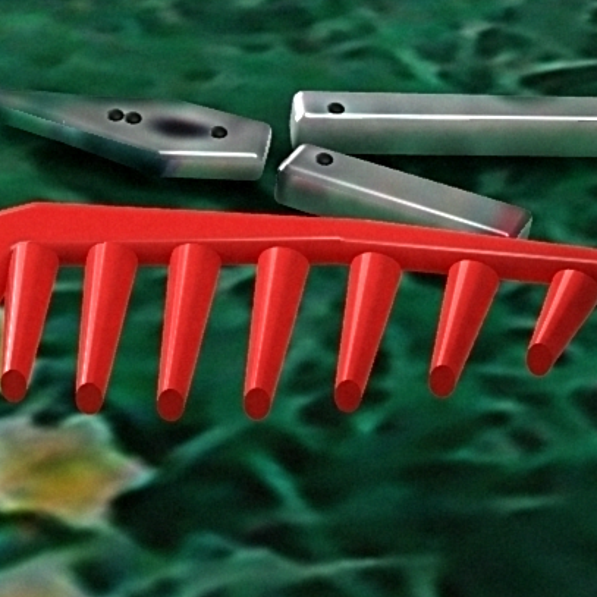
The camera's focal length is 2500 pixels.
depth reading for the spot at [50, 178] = 53 centimeters
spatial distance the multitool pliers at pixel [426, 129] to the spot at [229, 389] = 8 centimeters
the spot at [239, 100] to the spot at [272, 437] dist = 10 centimeters
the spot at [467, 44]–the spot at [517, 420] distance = 12 centimeters
